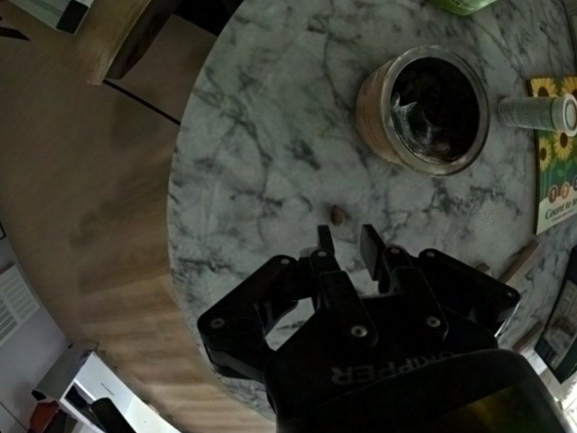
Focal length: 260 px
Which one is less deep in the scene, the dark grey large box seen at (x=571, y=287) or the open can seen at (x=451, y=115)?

the open can

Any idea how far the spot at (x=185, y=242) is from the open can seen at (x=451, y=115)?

~26.1 cm

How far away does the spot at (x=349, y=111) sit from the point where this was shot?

~18.8 cm

